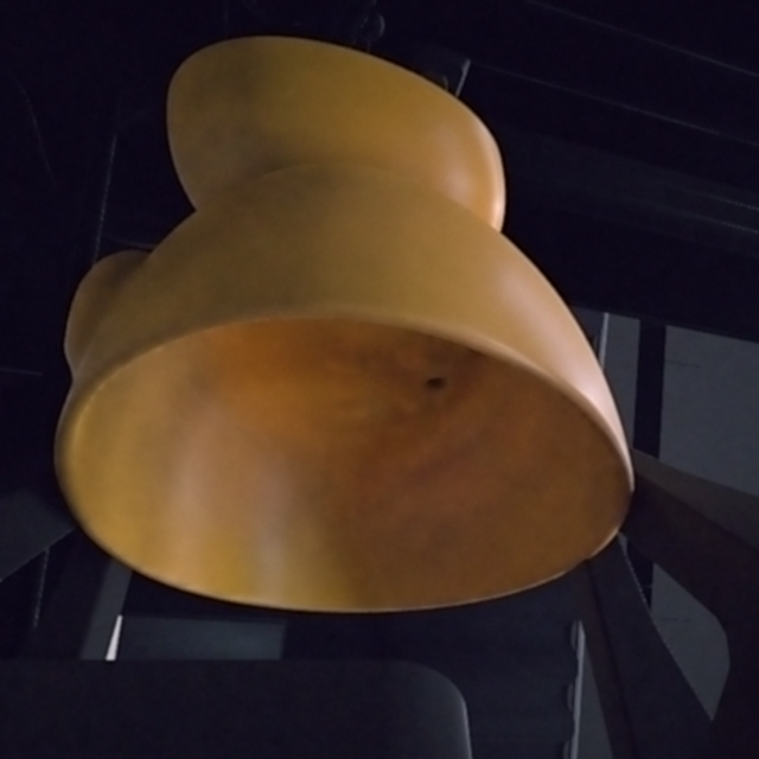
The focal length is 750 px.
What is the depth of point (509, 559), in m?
0.144
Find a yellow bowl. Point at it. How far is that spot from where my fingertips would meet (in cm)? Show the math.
Where the fingertips would meet: pixel (351, 456), depth ≈ 13.4 cm
Yellow bowl: pixel (282, 383), depth ≈ 13.6 cm
Forward = object depth - fingertip depth = 13.6 - 13.4 = 0.2 cm
Right of the fingertips ≈ -1.3 cm
Down from the fingertips ≈ -1.3 cm
Straight-line distance = sqrt(forward^2 + right^2 + down^2) = sqrt(0.2^2 + (-1.3)^2 + (-1.3)^2) = 1.8 cm
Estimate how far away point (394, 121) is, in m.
0.098
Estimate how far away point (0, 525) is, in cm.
8.6
